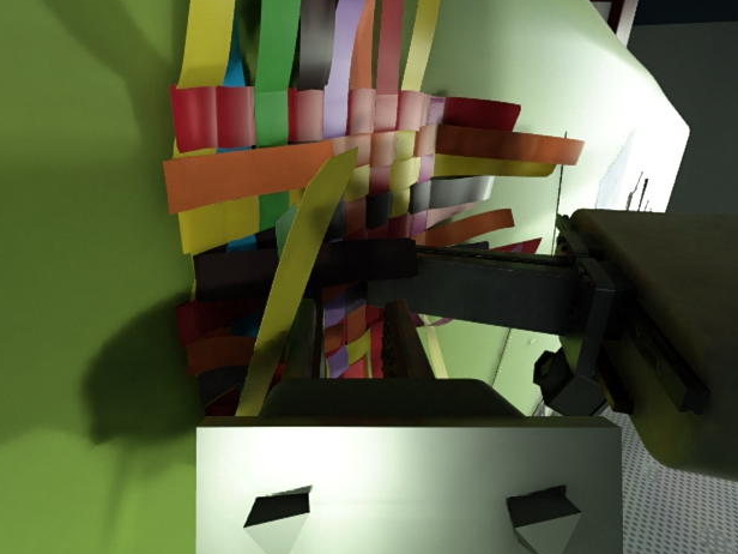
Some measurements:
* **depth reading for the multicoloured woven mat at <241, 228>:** 0.134 meters
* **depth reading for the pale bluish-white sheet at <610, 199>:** 0.739 meters
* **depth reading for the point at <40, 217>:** 0.091 meters
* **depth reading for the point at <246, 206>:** 0.132 meters
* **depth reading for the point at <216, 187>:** 0.120 meters
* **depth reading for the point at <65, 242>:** 0.097 meters
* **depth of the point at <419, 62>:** 0.181 meters
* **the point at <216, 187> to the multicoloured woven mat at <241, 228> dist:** 0.018 meters
